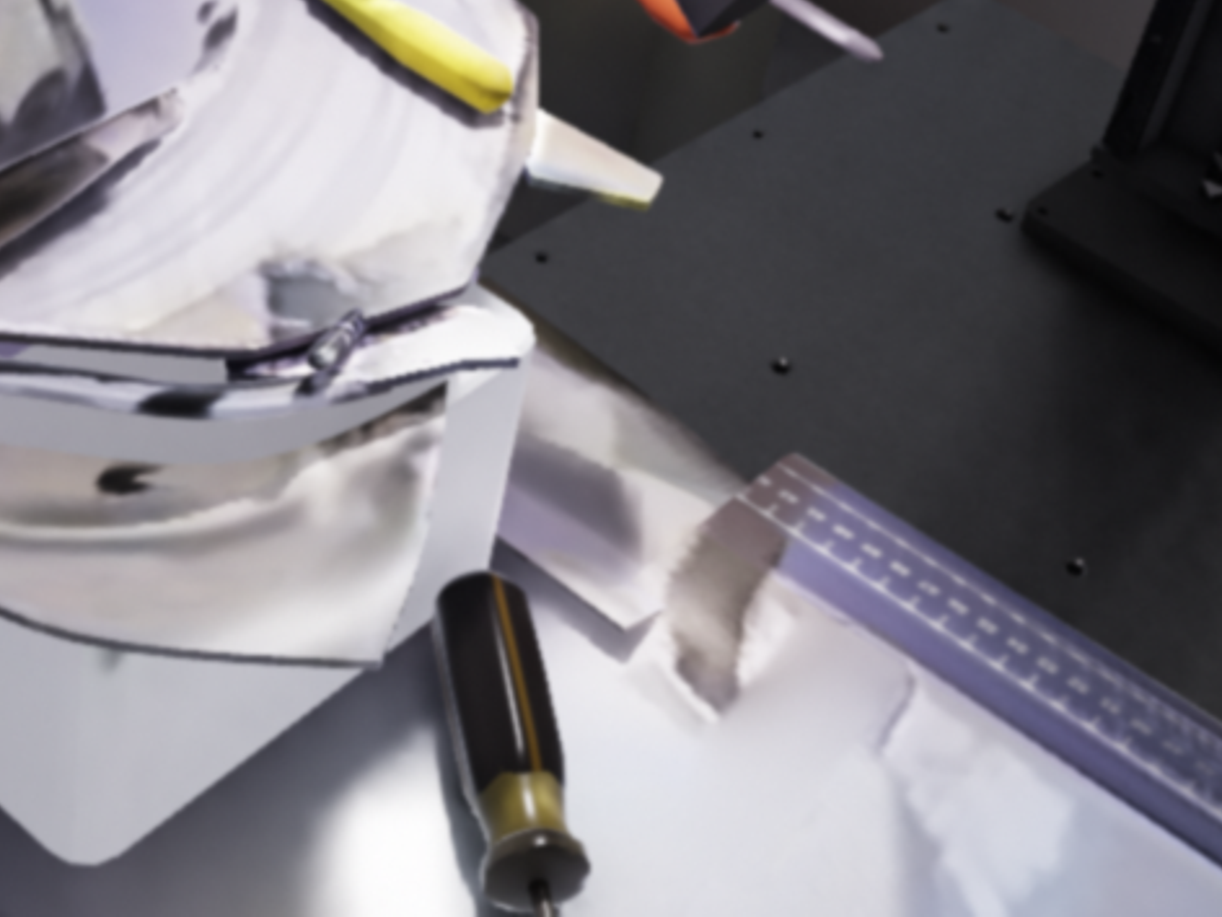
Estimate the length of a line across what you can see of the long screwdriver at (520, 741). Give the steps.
Actual size: about 2.7 cm
Endpoints: (456, 755), (558, 734)
Size in the image = sqrt((558 - 456)^2 + (755 - 734)^2) = 104 px
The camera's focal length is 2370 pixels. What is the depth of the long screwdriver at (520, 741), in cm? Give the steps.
Depth = focal length * actual size / size in the image = 2370 * 2.7 / 104 = 61.5 cm
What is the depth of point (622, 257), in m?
1.336
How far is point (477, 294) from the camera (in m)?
0.631
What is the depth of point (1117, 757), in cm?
65.1
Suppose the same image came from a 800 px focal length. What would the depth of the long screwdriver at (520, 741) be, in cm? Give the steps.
Depth = focal length * actual size / size in the image = 800 * 2.7 / 104 = 20.8 cm
